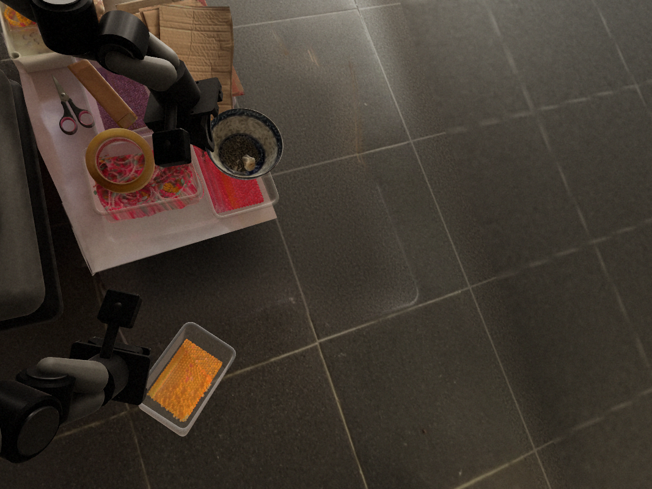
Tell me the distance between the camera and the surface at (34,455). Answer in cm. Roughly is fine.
About 47 cm from the camera.
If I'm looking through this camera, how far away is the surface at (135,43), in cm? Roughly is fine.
Its depth is about 57 cm.
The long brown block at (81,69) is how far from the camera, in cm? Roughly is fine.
It's roughly 82 cm from the lens.
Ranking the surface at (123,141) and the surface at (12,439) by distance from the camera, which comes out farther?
The surface at (123,141) is farther.
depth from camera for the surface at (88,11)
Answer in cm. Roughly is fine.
It's about 54 cm away.
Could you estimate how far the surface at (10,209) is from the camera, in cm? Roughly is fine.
82 cm.
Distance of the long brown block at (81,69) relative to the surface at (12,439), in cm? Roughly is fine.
61 cm
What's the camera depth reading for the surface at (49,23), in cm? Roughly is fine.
Roughly 53 cm.
